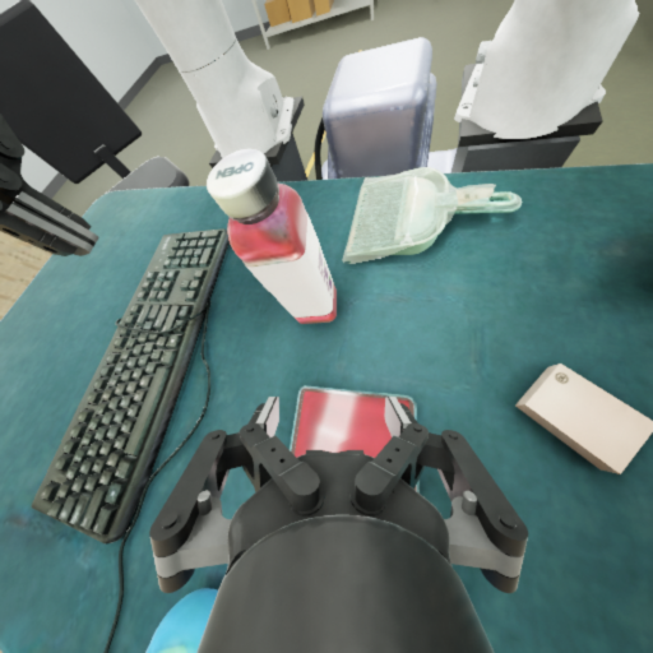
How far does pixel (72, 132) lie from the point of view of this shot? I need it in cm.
That's 105.2 cm.

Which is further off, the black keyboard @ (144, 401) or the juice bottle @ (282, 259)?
The black keyboard.

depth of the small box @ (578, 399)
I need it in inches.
Maybe 7.8 in.

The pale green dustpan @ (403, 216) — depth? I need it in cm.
Its depth is about 30.0 cm.

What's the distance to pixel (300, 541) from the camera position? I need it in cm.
Roughly 5.6 cm.

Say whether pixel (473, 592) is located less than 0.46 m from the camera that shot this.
Yes.

